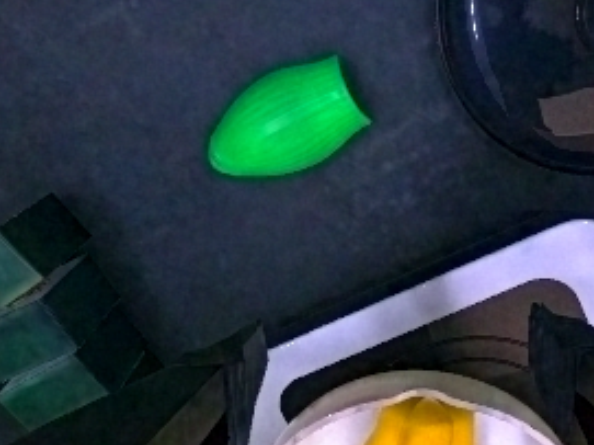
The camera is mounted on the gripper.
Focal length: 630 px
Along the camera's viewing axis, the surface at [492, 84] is 19.9 centimetres out.
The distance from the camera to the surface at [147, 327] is 26.7 centimetres.
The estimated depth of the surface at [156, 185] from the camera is 24.3 centimetres.
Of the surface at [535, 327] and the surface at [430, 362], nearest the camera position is the surface at [535, 327].
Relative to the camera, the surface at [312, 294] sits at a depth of 25.1 centimetres.
